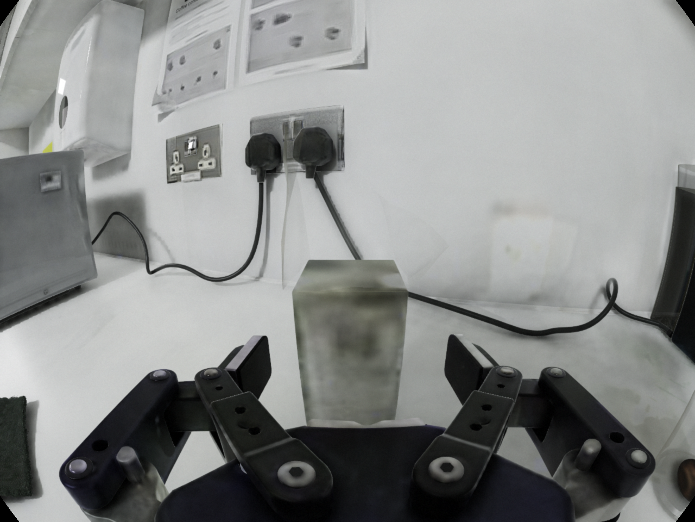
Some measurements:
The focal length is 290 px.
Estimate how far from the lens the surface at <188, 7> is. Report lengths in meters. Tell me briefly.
Approximately 0.343 metres.
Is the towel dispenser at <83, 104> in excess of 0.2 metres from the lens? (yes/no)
Yes.
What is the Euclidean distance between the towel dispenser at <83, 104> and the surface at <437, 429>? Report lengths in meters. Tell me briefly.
Around 0.689 metres.
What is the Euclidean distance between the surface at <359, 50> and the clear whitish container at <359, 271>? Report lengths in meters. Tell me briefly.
Straight line: 0.333 metres.
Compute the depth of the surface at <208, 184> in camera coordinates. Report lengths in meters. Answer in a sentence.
Its depth is about 0.427 metres.
